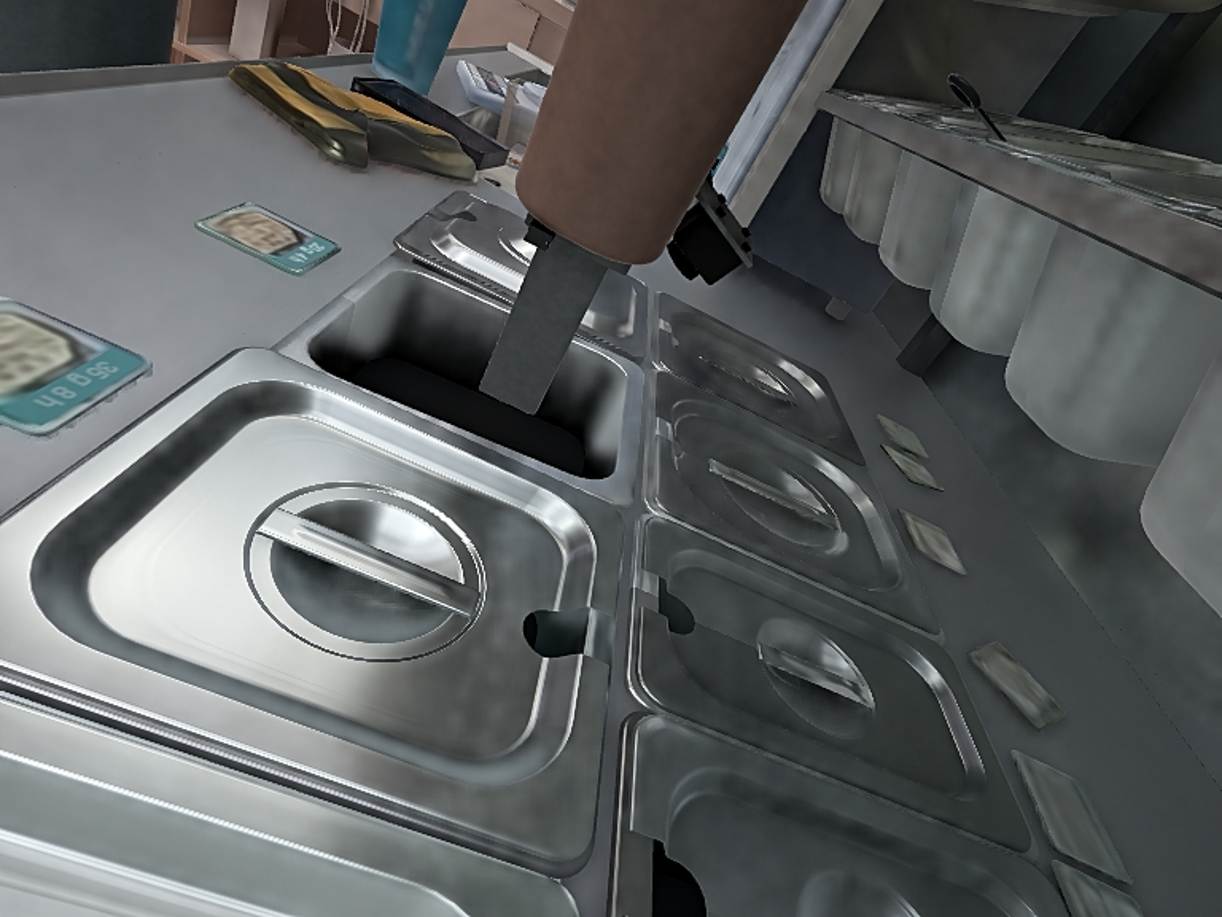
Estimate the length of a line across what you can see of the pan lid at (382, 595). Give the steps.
Real size ≈ 17.0 cm
Endpoints: (56, 482), (609, 674)
Apparent size = √((609 - 56)² + (674 - 482)²) = 585 px
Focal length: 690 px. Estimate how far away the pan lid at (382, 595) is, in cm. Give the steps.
Depth = focal length · real size / apparent size = 690 · 17.0 / 585 = 20.1 cm
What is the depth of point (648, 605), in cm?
26.7
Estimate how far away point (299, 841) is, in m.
0.150
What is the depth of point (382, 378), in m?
0.421
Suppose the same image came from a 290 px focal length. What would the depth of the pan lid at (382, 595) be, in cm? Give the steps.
Depth = focal length · real size / apparent size = 290 · 17.0 / 585 = 8.4 cm
